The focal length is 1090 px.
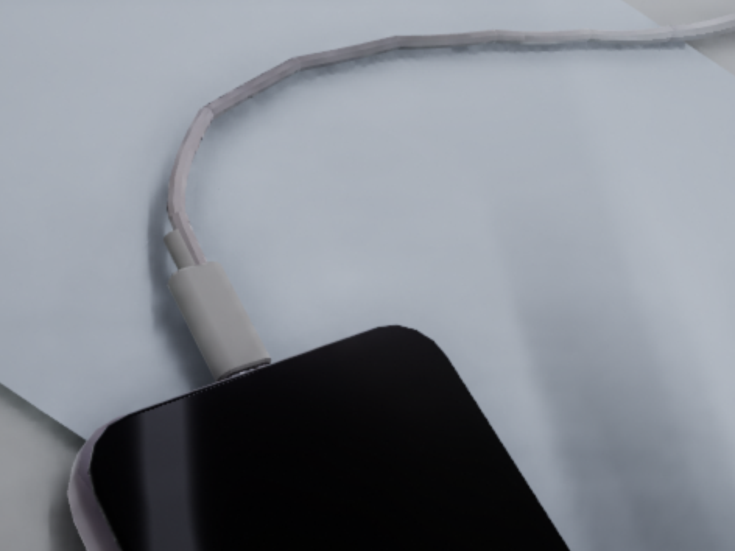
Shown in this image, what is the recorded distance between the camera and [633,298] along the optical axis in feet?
0.808

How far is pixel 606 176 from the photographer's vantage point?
268 millimetres

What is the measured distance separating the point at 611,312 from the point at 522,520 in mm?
74

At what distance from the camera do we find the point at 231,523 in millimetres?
161

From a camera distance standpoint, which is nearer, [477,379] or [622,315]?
[477,379]

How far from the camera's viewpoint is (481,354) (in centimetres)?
22.0

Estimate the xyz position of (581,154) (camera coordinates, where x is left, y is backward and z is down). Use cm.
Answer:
(-5.2, -26.9, -3.0)

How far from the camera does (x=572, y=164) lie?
10.45 inches

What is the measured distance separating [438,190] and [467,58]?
48 millimetres

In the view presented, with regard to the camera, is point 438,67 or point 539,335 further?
point 438,67

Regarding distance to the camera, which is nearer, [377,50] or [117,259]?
[117,259]

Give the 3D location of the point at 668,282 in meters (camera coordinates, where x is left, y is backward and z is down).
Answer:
(-0.069, -0.254, 0.002)

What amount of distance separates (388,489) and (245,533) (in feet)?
0.084

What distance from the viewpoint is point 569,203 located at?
0.257m

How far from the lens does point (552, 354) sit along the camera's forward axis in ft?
0.746

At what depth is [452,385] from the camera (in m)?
0.191

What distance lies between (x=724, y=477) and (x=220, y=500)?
115 millimetres
